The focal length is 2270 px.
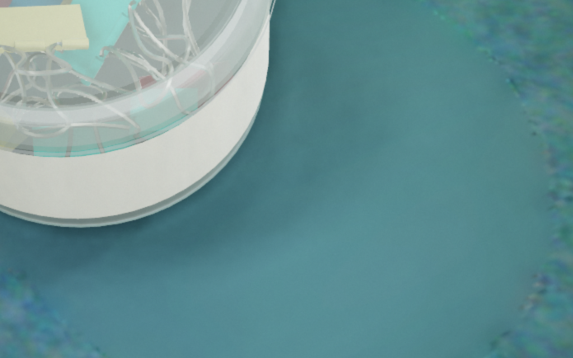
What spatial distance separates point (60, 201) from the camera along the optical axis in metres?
0.53

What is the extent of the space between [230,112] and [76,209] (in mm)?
44

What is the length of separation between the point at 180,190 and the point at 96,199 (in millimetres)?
24

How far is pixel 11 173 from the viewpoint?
52.2cm

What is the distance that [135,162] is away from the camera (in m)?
0.52

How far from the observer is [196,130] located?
0.52 m

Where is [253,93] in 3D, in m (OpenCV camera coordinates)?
(-0.008, -0.020, 0.545)

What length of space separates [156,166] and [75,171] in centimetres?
2.0

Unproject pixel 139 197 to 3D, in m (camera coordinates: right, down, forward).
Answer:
(-0.035, 0.004, 0.539)

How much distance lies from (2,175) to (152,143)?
38 millimetres

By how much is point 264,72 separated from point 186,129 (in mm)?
42

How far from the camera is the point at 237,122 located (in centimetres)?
54.3

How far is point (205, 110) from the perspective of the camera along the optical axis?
0.52 metres

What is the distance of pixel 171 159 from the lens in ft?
1.73

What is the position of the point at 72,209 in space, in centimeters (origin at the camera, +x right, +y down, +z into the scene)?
(-5.1, 0.7, 53.9)

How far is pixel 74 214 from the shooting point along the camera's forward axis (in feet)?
1.78

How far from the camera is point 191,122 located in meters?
0.52

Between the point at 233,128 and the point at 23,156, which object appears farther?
the point at 233,128
